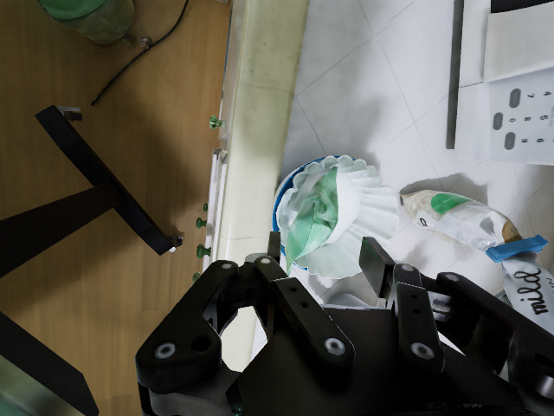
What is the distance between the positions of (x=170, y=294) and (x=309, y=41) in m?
1.270

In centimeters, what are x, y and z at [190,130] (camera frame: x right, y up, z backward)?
(-37.5, 33.4, -107.1)

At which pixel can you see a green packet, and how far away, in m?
[317, 207], 0.179 m

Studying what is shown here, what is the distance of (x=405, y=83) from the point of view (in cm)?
28.2

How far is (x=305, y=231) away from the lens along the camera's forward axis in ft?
0.618

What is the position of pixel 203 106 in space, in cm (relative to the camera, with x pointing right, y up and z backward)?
(-31.3, 43.5, -106.2)

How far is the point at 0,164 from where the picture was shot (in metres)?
0.939

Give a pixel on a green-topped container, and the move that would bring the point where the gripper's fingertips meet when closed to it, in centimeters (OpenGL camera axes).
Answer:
(110, 22), offset (-58.3, 64.1, -65.3)

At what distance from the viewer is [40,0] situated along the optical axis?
0.693m

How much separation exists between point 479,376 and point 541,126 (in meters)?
0.246

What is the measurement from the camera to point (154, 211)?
1114 millimetres

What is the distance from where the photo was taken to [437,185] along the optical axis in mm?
327

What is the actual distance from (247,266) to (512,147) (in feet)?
0.902

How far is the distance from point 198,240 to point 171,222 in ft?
0.490

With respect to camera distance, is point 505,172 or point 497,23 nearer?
point 497,23

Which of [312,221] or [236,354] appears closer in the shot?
[312,221]

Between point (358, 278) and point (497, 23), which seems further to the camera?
point (358, 278)

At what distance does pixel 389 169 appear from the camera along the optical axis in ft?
0.996

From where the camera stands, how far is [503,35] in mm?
213
